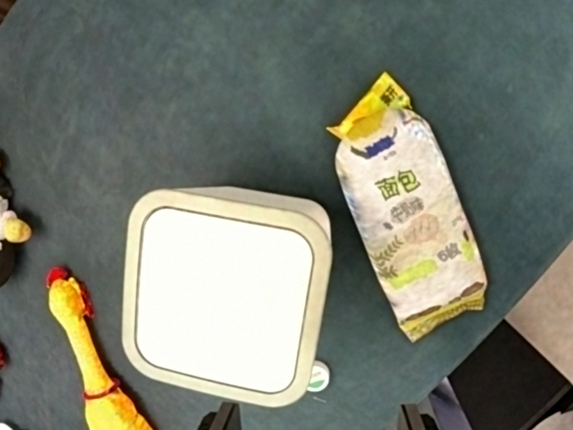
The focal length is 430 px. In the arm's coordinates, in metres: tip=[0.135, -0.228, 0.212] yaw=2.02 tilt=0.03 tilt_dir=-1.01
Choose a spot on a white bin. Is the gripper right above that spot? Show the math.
White bin: at (249, 302)
Spot straight below the gripper: (332, 280)
Gap right in the image ≈ -0.050 m
Gap up in the image ≈ 0.025 m (measured parallel to the ground, though from here the point appears below the landing spot)
Image right, in the arm's axes = (cos(yaw), sin(yaw)) = (cos(2.02), sin(2.02)) = (-0.434, 0.901)
Image up, in the arm's axes = (-sin(yaw), cos(yaw)) = (-0.901, -0.434)
Move = gap right * image right + gap up * image up = -0.050 * (-0.434, 0.901) + 0.025 * (-0.901, -0.434) = (-0.001, -0.056) m
Target = tip + move = (0.135, -0.228) + (-0.001, -0.056) = (0.134, -0.284) m
Length of the move = sqrt((-0.001)^2 + (-0.056)^2) = 0.056 m
Lined up (within 0.02 m)? 0.056 >= 0.02, so no
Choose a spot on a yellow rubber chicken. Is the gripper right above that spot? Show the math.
Yellow rubber chicken: at (116, 428)
Spot straight below the gripper: (332, 280)
Gap right in the image ≈ -0.241 m
Gap up in the image ≈ -0.173 m
Image right, in the arm's axes = (cos(yaw), sin(yaw)) = (cos(2.02), sin(2.02)) = (-0.434, 0.901)
Image up, in the arm's axes = (-sin(yaw), cos(yaw)) = (-0.901, -0.434)
Move = gap right * image right + gap up * image up = -0.241 * (-0.434, 0.901) + (-0.173) * (-0.901, -0.434) = (0.260, -0.142) m
Target = tip + move = (0.135, -0.228) + (0.260, -0.142) = (0.395, -0.370) m
Length of the move = sqrt(0.260^2 + (-0.142)^2) = 0.296 m
Lined up (within 0.02 m)? 0.296 >= 0.02, so no
